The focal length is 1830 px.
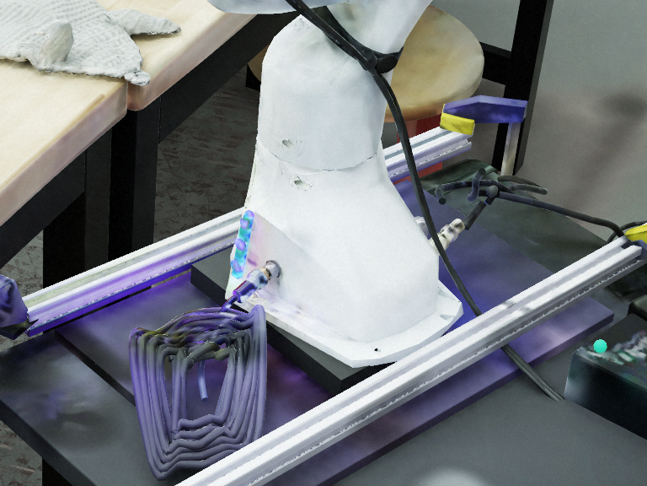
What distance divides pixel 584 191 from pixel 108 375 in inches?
75.36

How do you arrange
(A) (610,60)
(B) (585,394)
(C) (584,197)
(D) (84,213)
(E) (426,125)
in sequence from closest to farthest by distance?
(B) (585,394)
(D) (84,213)
(E) (426,125)
(C) (584,197)
(A) (610,60)

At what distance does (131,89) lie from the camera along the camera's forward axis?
5.767ft

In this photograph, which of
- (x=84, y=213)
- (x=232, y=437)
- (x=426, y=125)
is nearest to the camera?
(x=232, y=437)

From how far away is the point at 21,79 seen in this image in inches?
67.62

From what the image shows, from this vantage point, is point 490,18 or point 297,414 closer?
point 297,414

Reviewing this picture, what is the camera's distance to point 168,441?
60.57 inches

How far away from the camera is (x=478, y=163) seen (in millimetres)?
1929

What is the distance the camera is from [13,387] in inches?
62.12

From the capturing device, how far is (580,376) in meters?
1.606

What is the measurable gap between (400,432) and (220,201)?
67.42 inches

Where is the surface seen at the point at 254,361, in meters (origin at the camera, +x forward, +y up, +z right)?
(1.554, -0.101, -0.058)

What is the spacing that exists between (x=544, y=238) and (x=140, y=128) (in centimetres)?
41.7

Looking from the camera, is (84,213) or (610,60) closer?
(84,213)

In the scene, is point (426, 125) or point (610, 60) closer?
point (426, 125)

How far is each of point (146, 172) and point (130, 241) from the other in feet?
0.250

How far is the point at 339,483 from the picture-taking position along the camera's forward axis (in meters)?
1.514

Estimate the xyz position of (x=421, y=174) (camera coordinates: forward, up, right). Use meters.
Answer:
(2.473, 0.093, 0.133)

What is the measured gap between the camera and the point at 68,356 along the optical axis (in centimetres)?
161.8

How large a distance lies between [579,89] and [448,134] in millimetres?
1853

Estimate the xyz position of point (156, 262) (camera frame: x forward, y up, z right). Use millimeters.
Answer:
(1657, -18, -152)

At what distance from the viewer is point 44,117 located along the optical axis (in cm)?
166.8

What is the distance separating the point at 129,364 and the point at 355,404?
0.215 meters
